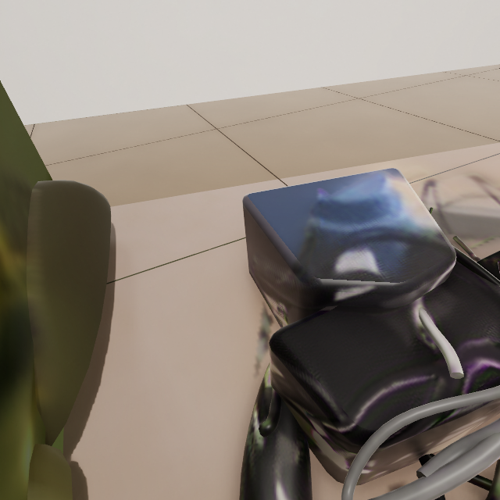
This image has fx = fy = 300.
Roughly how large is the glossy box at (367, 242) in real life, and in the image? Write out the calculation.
Real size ≈ 15.6 cm
Endpoints: (248, 263), (441, 229)
Apparent size = √((441 - 248)² + (263 - 229)²) = 196 px
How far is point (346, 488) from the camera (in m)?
0.125
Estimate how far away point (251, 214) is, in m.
0.250
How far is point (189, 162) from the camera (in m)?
0.549
